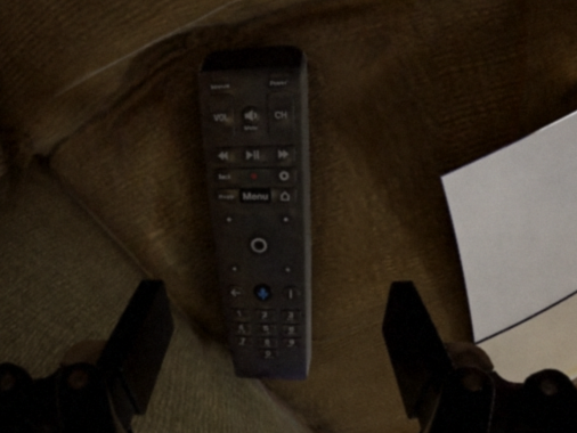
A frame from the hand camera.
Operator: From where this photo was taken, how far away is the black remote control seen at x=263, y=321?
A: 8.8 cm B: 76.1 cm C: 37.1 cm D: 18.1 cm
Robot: D
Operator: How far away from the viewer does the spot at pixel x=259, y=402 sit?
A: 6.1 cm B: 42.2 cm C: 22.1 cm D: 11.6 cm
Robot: C
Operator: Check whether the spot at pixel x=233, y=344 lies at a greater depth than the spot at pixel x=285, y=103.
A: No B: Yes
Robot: B
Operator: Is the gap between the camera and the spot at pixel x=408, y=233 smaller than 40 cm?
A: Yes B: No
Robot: A
